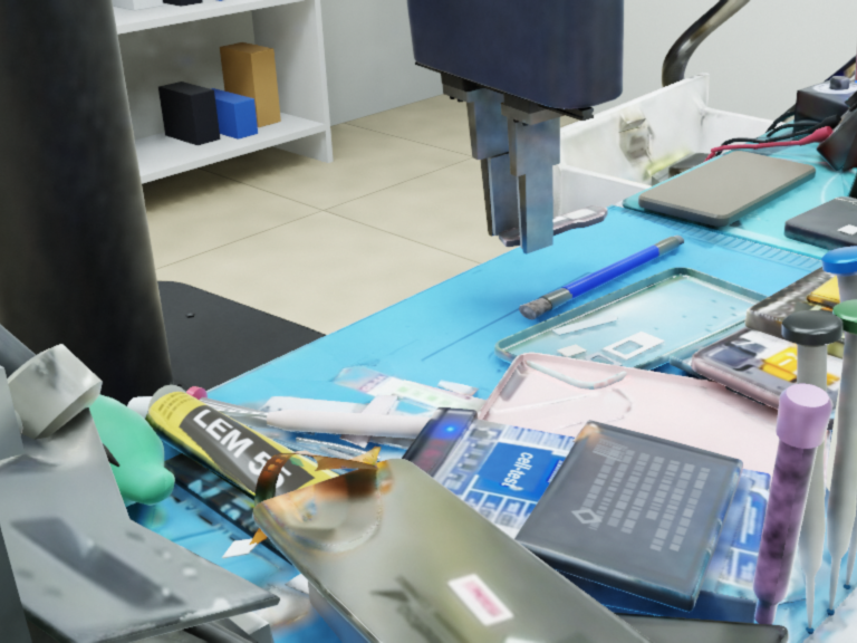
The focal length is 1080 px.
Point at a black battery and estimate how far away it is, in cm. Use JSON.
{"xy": [652, 500], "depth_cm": 41.2}
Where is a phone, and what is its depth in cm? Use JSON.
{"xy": [731, 199], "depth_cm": 75.5}
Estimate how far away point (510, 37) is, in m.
0.533
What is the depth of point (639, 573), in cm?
37.2
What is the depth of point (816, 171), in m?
0.838
